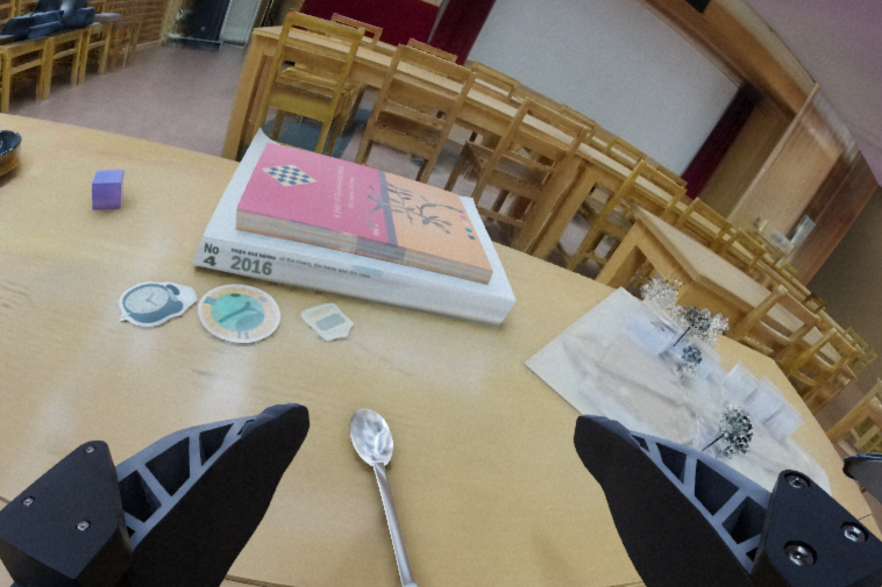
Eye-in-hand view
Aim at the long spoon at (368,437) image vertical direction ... Down
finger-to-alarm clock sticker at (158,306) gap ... 24.8 centimetres
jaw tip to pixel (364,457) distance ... 13.6 centimetres
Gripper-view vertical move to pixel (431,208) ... Up
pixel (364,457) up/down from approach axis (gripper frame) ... 7.1 centimetres down
